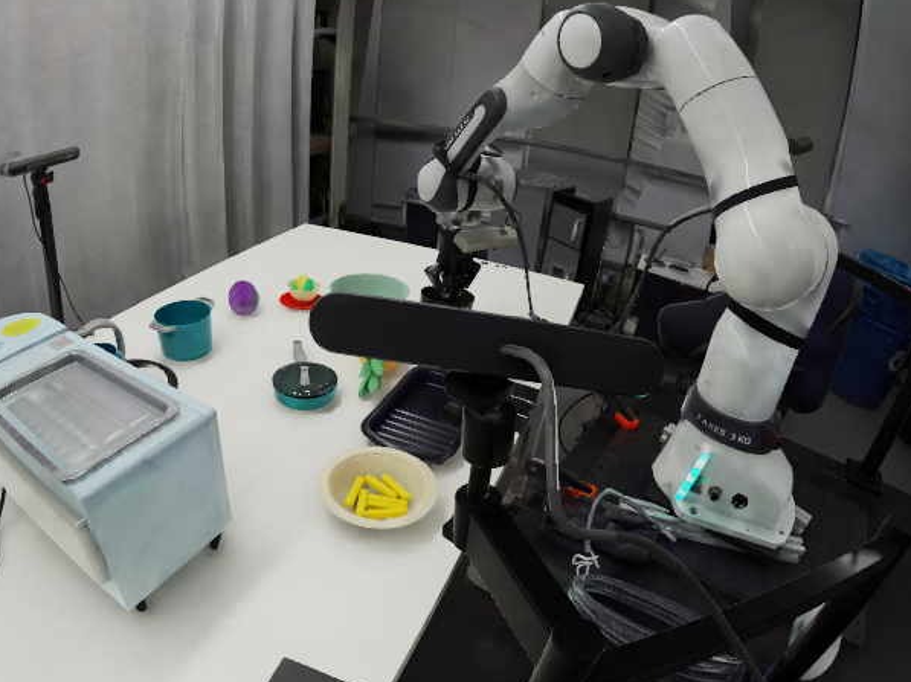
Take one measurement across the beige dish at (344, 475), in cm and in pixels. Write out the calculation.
Real size ~ 15.8 cm
Edge pixels: (317, 488), (437, 488)
Size in pixels = 437 - 317 = 120 px
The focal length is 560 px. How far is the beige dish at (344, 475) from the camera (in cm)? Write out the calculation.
Depth = focal length * real size / size in pixels = 560 * 15.8 / 120 = 73.7 cm
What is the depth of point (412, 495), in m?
0.766
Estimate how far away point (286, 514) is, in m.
0.720
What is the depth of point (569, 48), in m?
0.577
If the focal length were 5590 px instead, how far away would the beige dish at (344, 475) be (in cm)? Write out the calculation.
Depth = focal length * real size / size in pixels = 5590 * 15.8 / 120 = 736.0 cm
